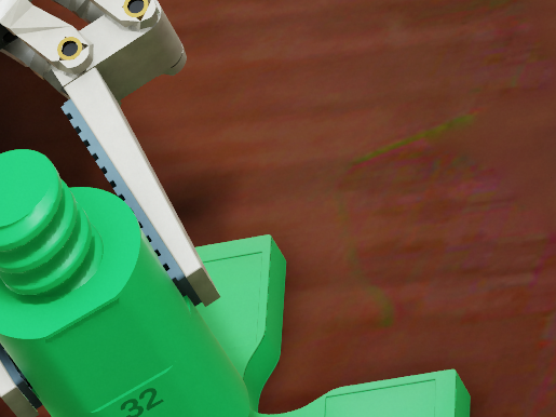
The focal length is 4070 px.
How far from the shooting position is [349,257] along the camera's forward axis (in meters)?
1.019

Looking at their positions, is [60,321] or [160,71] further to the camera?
[160,71]

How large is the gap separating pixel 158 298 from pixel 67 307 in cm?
2.2

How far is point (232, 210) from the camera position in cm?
104.2

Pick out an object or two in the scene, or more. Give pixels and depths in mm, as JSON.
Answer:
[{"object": "green column", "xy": [86, 279], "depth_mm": 911}]

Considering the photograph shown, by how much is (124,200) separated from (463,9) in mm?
152

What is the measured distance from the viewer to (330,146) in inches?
41.05

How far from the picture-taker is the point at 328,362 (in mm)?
1002

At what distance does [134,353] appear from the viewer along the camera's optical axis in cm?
92.0

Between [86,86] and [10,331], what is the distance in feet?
0.228

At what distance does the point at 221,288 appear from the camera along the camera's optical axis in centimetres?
101.3

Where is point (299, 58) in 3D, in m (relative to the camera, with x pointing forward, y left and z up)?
(1.064, -0.006, 0.039)

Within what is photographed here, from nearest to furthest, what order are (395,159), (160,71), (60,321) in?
1. (60,321)
2. (160,71)
3. (395,159)

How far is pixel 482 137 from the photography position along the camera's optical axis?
1.026 m

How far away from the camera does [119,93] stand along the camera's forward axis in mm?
967

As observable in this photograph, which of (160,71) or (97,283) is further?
(160,71)

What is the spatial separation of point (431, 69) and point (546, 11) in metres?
0.033

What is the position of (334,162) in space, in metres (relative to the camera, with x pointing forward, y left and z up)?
(1.039, -0.014, 0.012)
